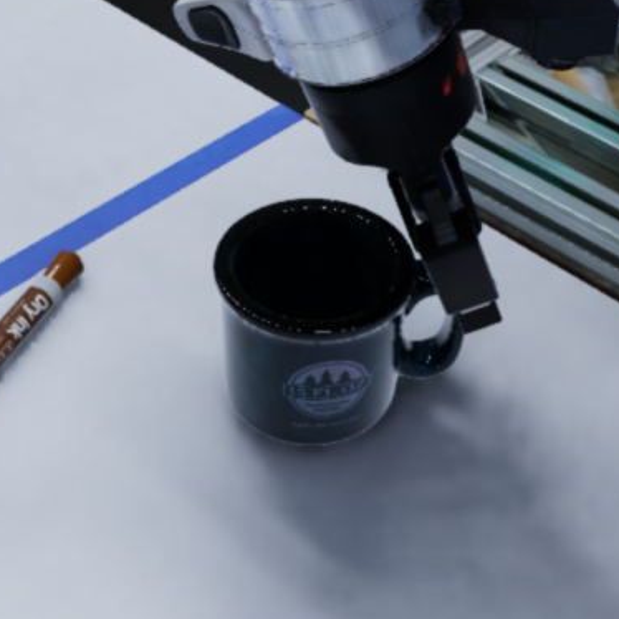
### is the spot at (510,328) behind the spot at (316,364) depth-wise
Reply YES or NO.
YES

### The dark teal mug seen at (336,356) or the spot at (110,194), which one's closer?
the dark teal mug seen at (336,356)

### What's the distance to the spot at (272,475) from the camera position?
27.4 inches

### Tell which is farther away: the spot at (179,467) or the spot at (113,267).
the spot at (113,267)

### Estimate, in the real 3D scene, the distance from the spot at (179,467) to the dark teal mug seen at (336,356).
4.2 inches

### Estimate how far from the lens the spot at (50,490) is.
27.0 inches

